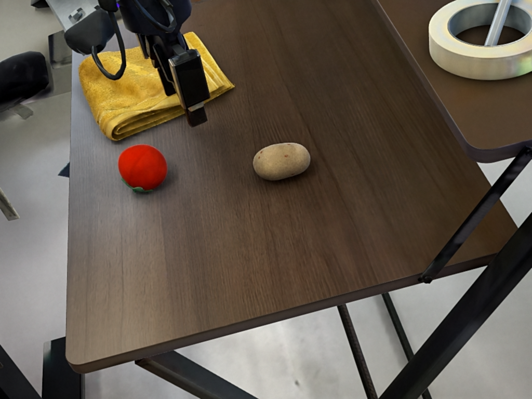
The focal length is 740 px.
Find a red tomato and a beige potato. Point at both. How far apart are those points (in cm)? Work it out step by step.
Red tomato: pixel (133, 168), depth ≈ 82.6 cm
Beige potato: pixel (270, 159), depth ≈ 80.7 cm
Gap in the image plane ≈ 15.2 cm
Depth gap = 82.6 − 80.7 = 1.9 cm
Total distance = √(gap in the image plane² + depth gap²) = √(15.2² + 1.9²) = 15.3 cm
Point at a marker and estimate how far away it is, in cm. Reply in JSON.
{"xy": [496, 26], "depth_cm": 69.8}
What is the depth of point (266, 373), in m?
1.486
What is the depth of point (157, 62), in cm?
86.2
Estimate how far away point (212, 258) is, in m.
0.761
